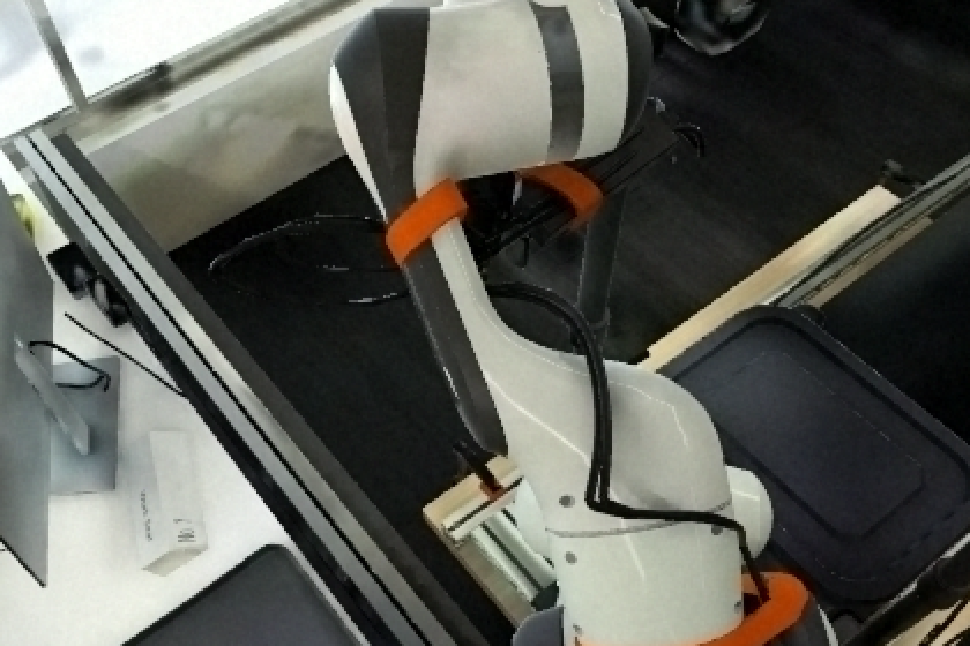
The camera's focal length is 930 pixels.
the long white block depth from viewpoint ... 1.40m.
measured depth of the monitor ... 1.24m.
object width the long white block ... 0.10m.
